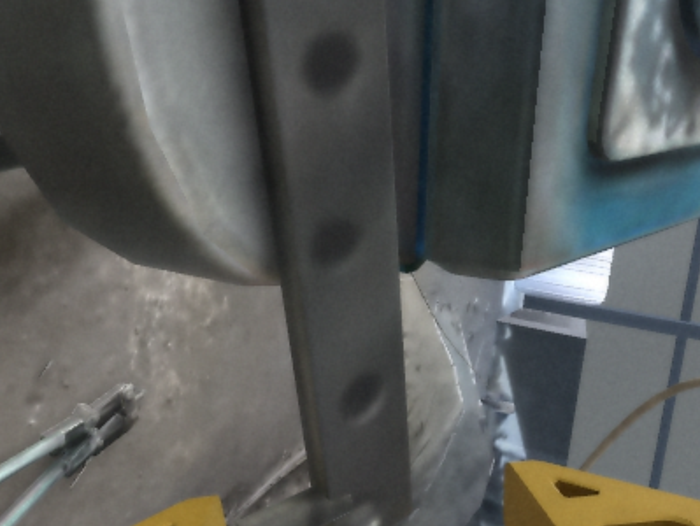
Camera-to-grey flat bar at [350, 197] range in mm?

Approx. 99 mm.

Give me the range from the camera to the bolt cutter at [79, 439]. In mm, please.

Approx. 1082 mm.

Tell me the distance between the point at [585, 204] and the bolt cutter at [79, 439]. In mm, please.

Approx. 1144 mm.

Camera-to-point at [258, 263] range in mm?

Approx. 102 mm.

For my depth test, please say which of the point at [307, 298] and the point at [585, 204] is the farther object.

The point at [585, 204].

What's the range from the camera to the point at [451, 63] in mm?

Approx. 112 mm.

Roughly how far is the point at [353, 404] from the grey flat bar at [350, 197] in the actual scene in mm?

Approx. 43 mm.

how far away is the point at [360, 342] from the camera in this shot
In mm, please.

Approx. 112 mm.

